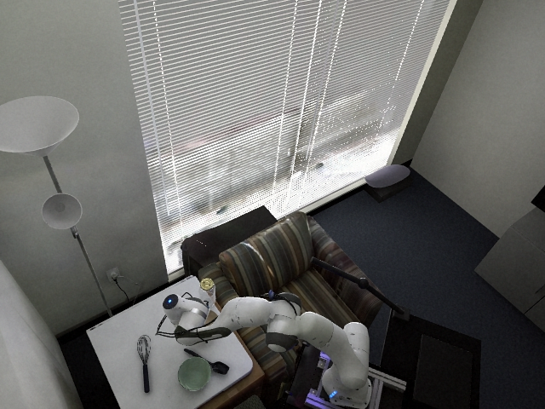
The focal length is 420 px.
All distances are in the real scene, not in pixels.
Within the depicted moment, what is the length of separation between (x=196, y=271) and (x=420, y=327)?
137.2 centimetres

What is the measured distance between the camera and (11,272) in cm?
203.3

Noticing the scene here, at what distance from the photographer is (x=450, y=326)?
9.793 ft

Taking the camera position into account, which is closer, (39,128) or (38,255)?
(39,128)

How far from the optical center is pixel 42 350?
6.257ft

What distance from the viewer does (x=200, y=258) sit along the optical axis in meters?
2.59

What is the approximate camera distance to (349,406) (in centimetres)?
180.5

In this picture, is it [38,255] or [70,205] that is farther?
[38,255]

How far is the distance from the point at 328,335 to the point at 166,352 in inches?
36.24

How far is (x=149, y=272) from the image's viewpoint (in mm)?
2711

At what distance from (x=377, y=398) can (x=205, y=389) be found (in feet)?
2.56

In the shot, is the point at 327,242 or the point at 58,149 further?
the point at 327,242

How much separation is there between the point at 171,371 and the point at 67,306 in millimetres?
903

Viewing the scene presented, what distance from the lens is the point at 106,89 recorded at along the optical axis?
1.70 metres

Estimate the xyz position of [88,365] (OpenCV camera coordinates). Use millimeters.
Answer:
(-1147, 1004, 2598)

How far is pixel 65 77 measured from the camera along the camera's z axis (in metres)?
1.57

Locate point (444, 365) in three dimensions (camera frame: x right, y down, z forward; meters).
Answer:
(0.830, 0.781, 2.011)

